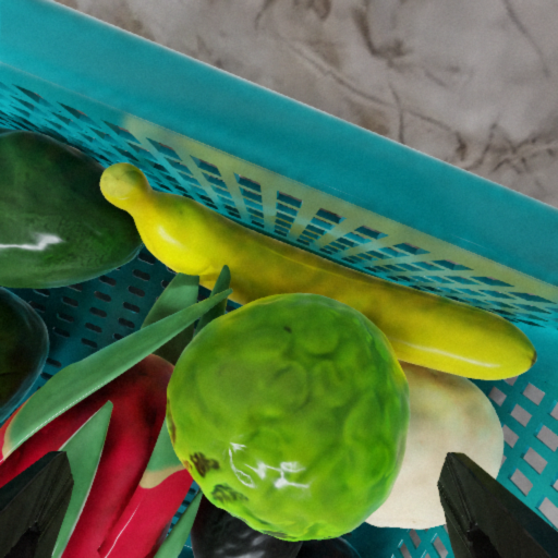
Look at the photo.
point-to-point distance the spot at (33, 438)–the yellow banana seen at (191, 223) - 0.091 metres
point-to-point distance the spot at (343, 158)–the round green fruit seen at (320, 376) - 0.052 metres
point-to-point distance the spot at (502, 190)–the spot at (537, 105) - 0.131 metres
point-to-point distance the spot at (44, 50)–the spot at (496, 339) - 0.145 metres
the spot at (185, 517) depth from viewpoint - 0.140 metres
